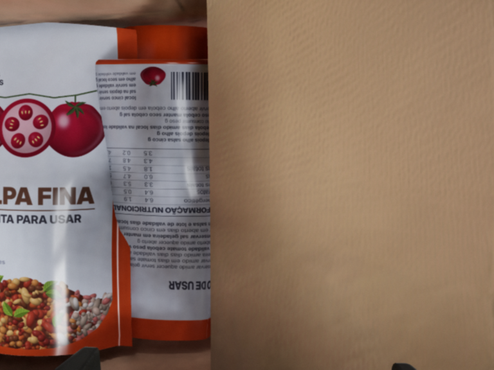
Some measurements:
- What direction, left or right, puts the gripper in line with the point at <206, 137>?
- left
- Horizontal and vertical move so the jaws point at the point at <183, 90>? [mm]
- 31 millimeters to the left; 6 millimeters up
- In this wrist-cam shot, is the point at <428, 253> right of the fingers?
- yes
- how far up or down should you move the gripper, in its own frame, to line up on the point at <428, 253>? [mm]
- 29 millimeters down
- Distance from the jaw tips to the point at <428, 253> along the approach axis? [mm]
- 96 millimeters
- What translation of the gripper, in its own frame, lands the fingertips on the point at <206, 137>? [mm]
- 19 millimeters to the left; 18 millimeters down; 187 millimeters forward
